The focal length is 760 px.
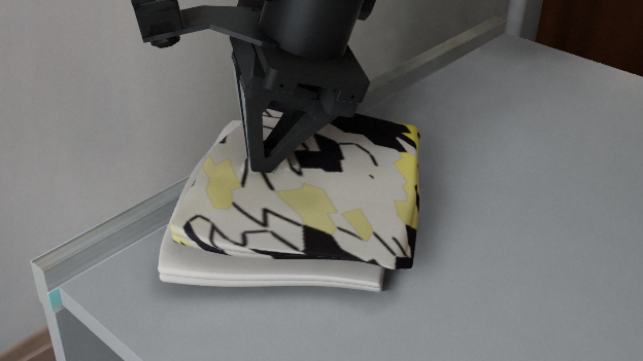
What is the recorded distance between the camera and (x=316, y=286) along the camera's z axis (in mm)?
504

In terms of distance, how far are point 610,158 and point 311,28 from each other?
1.086ft

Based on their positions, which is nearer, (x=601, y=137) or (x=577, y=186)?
(x=577, y=186)

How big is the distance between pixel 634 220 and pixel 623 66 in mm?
1587

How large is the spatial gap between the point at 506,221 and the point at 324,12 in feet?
0.75

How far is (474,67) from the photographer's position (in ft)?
2.61

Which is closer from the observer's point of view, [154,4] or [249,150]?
[154,4]

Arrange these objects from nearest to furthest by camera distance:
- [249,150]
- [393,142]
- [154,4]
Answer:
[154,4]
[249,150]
[393,142]

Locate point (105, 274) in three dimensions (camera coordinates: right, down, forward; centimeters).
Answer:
(-14.4, 6.3, 51.0)

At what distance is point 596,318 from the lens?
48.6cm

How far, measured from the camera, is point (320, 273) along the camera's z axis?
0.49 metres

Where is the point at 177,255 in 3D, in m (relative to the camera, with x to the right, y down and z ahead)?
(-0.092, 0.048, 0.489)

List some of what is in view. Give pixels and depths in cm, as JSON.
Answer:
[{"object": "patterned shirt", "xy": [377, 202], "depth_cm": 51.6}]

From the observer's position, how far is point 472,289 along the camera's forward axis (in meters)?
0.51

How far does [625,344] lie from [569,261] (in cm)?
7.9

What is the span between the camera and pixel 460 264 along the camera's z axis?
527 mm

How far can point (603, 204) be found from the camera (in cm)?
59.2

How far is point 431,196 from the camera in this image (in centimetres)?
59.4
